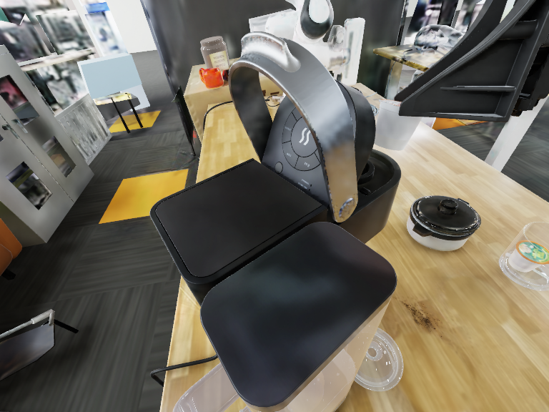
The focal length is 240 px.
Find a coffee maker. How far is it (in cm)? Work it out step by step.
Position in the image: (195, 219)
Endpoints: (149, 212), (371, 107)
Size in pixels = √((371 − 149)² + (212 − 107)²) = 246 px
True size ≈ 22.3 cm
Depth = focal length × true size ÷ size in pixels = 240 × 22.3 ÷ 246 = 21.8 cm
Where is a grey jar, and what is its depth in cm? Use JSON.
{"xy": [212, 51], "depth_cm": 154.9}
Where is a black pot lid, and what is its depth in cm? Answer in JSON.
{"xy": [448, 208], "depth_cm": 49.8}
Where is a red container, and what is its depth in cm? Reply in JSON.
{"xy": [214, 74], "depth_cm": 135.1}
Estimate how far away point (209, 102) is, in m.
1.46
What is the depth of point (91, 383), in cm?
104.8
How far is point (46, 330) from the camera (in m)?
1.08
